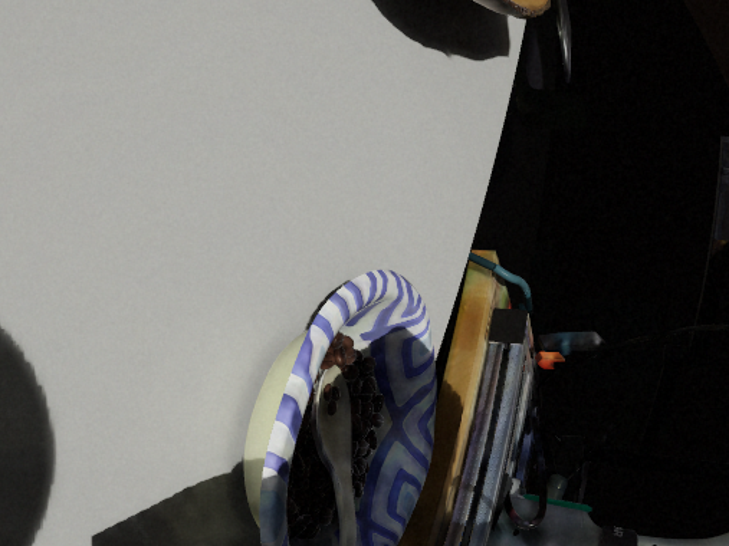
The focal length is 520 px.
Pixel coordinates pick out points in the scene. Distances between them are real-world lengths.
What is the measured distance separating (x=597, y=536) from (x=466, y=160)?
1.201 ft

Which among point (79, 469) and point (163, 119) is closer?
point (79, 469)

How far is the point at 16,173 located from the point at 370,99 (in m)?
0.199

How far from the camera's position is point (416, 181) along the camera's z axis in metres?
0.331

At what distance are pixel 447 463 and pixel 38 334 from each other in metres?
0.401

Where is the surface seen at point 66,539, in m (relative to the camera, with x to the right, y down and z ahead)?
(-0.082, 0.074, 0.114)

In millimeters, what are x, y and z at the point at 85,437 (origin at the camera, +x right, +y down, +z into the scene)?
(-76, 45, 123)

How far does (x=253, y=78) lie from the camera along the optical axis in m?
0.183

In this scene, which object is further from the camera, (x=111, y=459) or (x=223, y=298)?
(x=223, y=298)

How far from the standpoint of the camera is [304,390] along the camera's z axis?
0.155 metres

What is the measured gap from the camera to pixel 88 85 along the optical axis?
0.395 ft

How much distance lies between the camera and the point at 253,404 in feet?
0.627

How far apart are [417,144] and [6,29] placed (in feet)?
0.873

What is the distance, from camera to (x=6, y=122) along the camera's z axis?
10.0cm

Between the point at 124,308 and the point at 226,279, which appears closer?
the point at 124,308

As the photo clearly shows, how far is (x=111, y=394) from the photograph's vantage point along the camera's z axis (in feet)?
0.432

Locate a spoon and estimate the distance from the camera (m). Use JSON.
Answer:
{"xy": [337, 431], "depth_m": 0.232}

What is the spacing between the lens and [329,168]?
0.771ft
